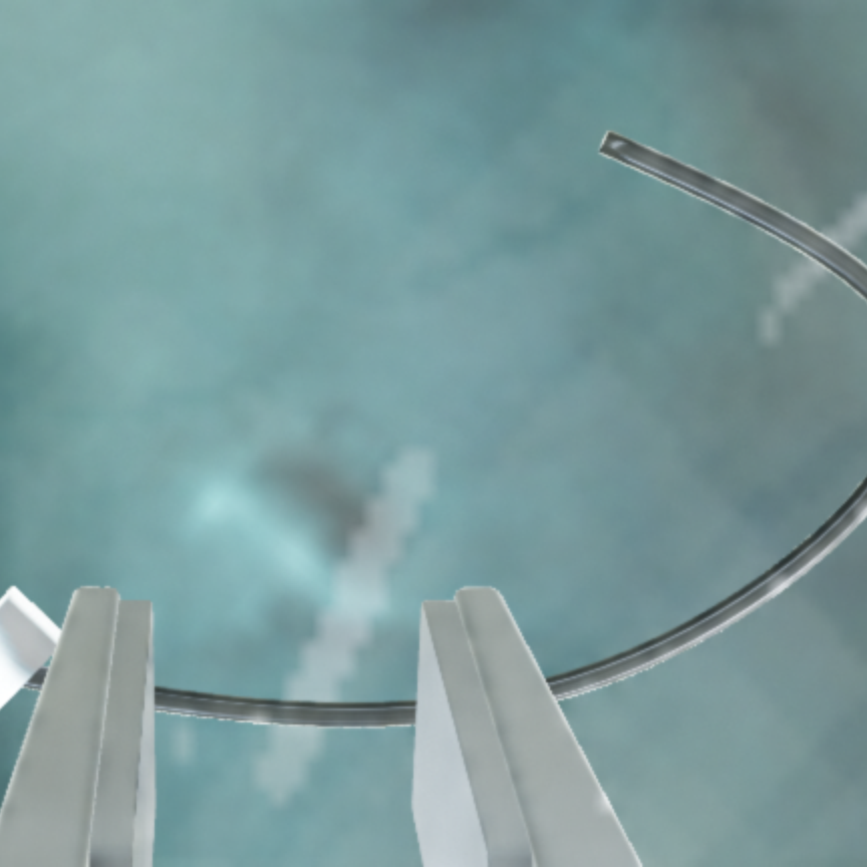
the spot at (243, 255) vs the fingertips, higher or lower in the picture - higher
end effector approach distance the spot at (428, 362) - 8 centimetres
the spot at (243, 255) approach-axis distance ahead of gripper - 9 centimetres
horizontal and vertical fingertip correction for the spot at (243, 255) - 0 centimetres left / 2 centimetres up
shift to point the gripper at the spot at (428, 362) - 2 centimetres right / 1 centimetre up
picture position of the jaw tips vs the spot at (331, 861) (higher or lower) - higher
